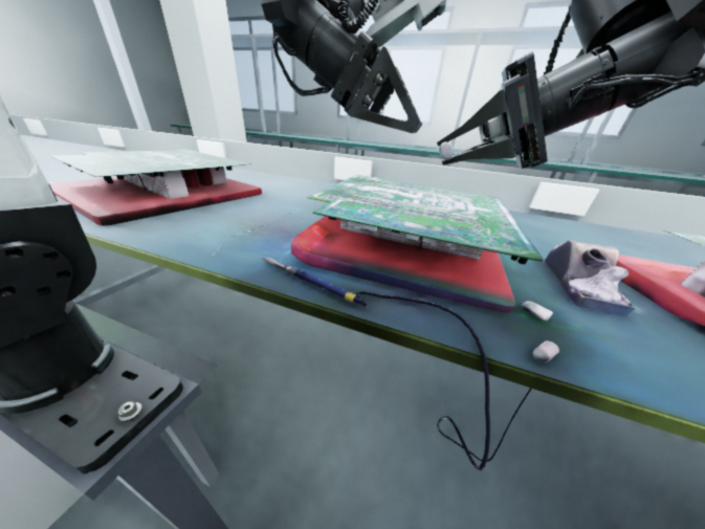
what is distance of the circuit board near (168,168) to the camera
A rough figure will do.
Its depth is about 59 centimeters.
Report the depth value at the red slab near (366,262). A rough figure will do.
Roughly 39 centimeters.
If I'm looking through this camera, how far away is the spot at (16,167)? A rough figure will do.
Roughly 14 centimeters from the viewpoint.
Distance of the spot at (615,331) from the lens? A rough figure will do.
The spot at (615,331) sits about 31 centimeters away.
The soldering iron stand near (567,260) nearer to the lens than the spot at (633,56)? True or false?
False.
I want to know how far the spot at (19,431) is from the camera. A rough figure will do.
The depth is 17 centimeters.
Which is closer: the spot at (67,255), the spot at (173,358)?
the spot at (67,255)
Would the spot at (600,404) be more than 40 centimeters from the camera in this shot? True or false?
False.
